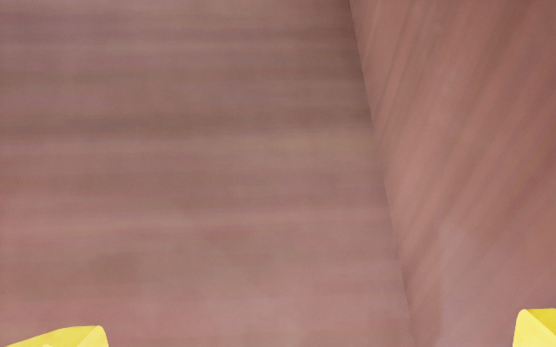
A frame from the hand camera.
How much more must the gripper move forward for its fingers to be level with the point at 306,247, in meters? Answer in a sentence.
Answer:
Counting only the direction the gripper points, the point at 306,247 is ahead of the jaw tips by 0.163 m.
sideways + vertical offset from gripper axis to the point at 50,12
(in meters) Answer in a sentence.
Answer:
It's 0.133 m to the left and 0.030 m down in the gripper's frame.
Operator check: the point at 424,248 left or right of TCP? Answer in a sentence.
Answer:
From the hand's current position, the point at 424,248 is to the right.
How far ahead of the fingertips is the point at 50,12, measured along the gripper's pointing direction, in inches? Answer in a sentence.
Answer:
Along the tool axis, the point at 50,12 sits beyond the tool tip by 11.2 in.
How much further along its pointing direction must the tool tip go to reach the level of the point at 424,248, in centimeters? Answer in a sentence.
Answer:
The point at 424,248 lies ahead of the gripper tips, along the gripper axis, by 13.4 cm.
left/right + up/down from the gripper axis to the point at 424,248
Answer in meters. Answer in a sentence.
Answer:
It's 0.053 m to the right and 0.081 m down in the gripper's frame.
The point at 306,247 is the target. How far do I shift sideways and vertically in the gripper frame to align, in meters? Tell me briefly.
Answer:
It's 0.008 m to the right and 0.102 m down.
